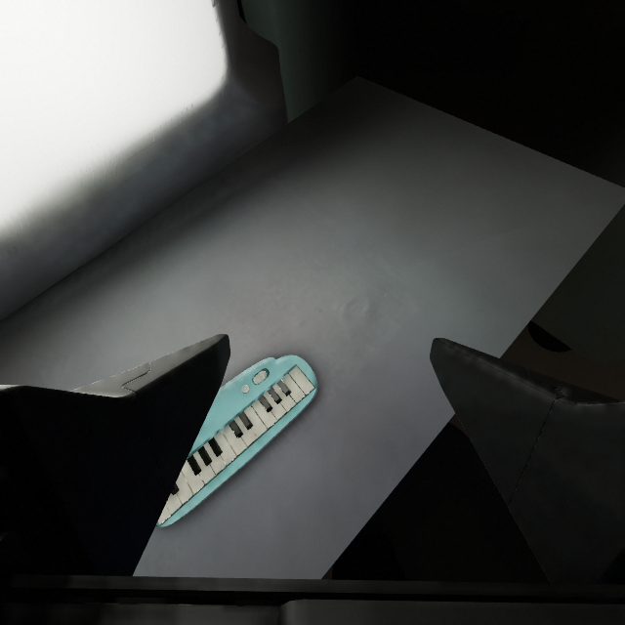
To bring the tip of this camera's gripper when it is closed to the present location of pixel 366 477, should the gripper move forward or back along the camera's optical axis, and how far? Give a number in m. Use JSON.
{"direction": "forward", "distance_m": 0.187}

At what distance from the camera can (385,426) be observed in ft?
1.04

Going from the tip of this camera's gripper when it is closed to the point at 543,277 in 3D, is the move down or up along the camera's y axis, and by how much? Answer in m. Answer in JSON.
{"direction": "up", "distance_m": 0.065}

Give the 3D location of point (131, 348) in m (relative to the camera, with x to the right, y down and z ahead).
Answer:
(-0.276, 0.054, 0.394)

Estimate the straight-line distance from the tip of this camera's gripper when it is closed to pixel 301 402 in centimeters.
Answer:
23.0

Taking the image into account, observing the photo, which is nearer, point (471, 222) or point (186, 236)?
point (471, 222)

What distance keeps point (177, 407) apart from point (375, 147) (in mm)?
591

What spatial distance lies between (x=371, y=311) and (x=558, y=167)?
42.9cm

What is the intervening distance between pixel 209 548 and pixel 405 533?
61.0 cm

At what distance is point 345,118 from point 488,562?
1096 millimetres

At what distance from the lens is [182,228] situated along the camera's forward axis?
1.584 ft

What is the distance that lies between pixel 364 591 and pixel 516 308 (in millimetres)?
428

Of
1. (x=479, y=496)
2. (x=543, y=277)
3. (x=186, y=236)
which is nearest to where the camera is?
(x=543, y=277)

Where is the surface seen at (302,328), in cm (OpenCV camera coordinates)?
(-1.5, 2.4, 38.0)

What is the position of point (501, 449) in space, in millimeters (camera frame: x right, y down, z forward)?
(54, 39, 75)

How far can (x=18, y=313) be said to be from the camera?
44.1 cm

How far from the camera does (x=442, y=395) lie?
32.5 centimetres

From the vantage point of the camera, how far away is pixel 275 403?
1.048 ft

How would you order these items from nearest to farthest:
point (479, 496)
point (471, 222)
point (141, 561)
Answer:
point (141, 561)
point (471, 222)
point (479, 496)

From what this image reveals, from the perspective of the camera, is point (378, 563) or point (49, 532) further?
point (378, 563)

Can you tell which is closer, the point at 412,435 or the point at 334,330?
the point at 412,435

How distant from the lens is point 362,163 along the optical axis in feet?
1.65

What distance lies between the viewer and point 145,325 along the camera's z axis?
1.338 feet

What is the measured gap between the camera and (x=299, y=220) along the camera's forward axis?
0.46 metres

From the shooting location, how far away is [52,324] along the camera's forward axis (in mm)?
426

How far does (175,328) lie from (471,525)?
852 mm

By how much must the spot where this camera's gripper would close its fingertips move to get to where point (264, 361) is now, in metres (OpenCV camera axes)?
(-0.071, 0.049, 0.227)
